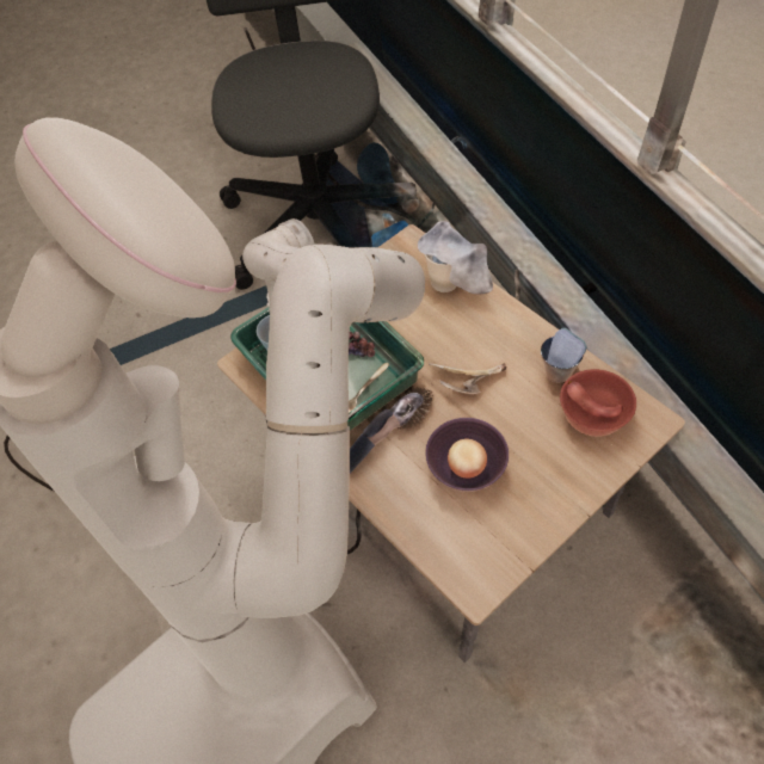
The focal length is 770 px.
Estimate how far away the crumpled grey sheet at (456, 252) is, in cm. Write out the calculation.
Real size ~ 18.6 cm
Endpoints: (432, 228), (492, 288)
Size in the image = sqrt((492 - 432)**2 + (288 - 228)**2) = 85 px
Distance = focal length * real size / size in the image = 770 * 18.6 / 85 = 168.5 cm
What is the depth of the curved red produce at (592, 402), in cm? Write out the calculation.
Real size ~ 11.2 cm
Endpoints: (567, 389), (617, 415)
Size in the image = sqrt((617 - 567)**2 + (415 - 389)**2) = 56 px
Distance = focal length * real size / size in the image = 770 * 11.2 / 56 = 154.0 cm
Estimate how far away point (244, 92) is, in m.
2.132
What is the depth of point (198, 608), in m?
1.046
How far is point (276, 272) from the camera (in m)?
1.306
